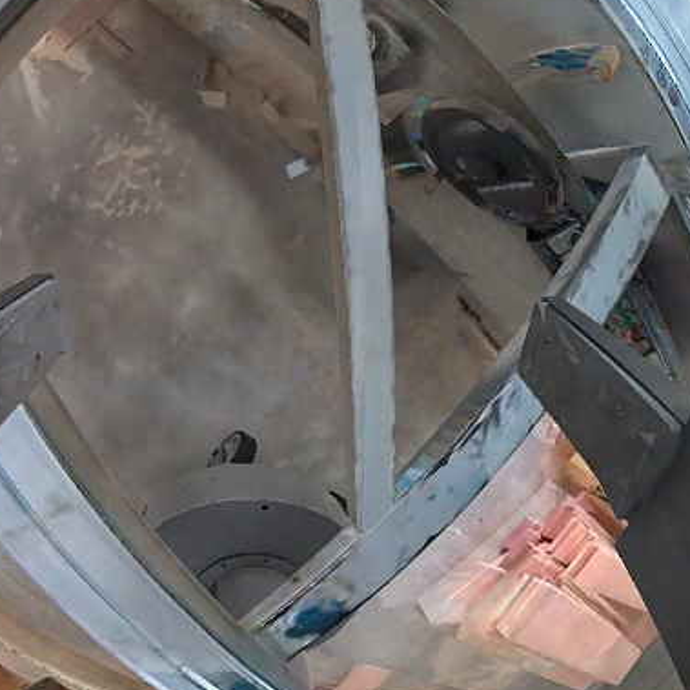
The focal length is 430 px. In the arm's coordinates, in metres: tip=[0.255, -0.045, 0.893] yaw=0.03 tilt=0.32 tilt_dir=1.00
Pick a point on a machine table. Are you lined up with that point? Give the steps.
Machine table: at (649, 28)
Spot straight below the gripper: (229, 254)
Error right in the picture ≈ 0.297 m
Error up in the picture ≈ 0.221 m
Picture right, in the arm's axes = (cos(yaw), sin(yaw)) = (cos(0.03), sin(0.03)) = (1.000, 0.030)
Picture up, in the arm's axes = (-sin(yaw), cos(yaw)) = (-0.030, 1.000)
Move = error right × picture right + error up × picture up = 0.297 × (1.000, 0.030) + 0.221 × (-0.030, 1.000) = (0.290, 0.230) m
Target = tip + move = (0.255, -0.045) + (0.290, 0.230) = (0.545, 0.185) m
Length of the move = √(0.290² + 0.230²) = 0.370 m
Lined up (within 0.02 m)? 0.370 ≥ 0.02, so no
